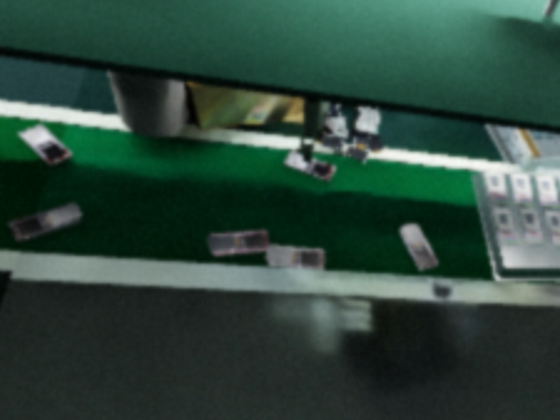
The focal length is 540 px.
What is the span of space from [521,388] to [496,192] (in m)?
0.587

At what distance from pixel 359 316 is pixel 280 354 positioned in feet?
0.678

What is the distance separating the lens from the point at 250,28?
108.1 cm

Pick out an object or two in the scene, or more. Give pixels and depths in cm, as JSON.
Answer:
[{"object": "clear plastic tray", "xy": [504, 269], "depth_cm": 133.0}, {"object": "phone", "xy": [28, 224], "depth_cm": 140.2}, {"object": "green conveyor belt", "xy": [130, 175], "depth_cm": 152.3}]

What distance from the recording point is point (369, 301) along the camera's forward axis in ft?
4.234

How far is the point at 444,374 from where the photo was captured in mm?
1167

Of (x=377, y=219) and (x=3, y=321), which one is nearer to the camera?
(x=3, y=321)

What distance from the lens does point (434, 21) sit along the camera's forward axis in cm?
115.3

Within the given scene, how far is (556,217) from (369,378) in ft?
2.438

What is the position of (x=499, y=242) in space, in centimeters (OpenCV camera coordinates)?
(58.1, 7.9, 137.6)

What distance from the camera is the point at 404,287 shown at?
4.327 ft

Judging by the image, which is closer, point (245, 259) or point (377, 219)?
point (245, 259)

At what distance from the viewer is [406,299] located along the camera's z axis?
4.254ft

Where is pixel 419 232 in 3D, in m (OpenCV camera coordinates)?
(0.371, 0.057, 1.422)

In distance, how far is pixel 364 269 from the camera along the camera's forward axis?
1.356 metres

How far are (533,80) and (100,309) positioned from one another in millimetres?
1018

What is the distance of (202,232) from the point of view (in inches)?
55.72
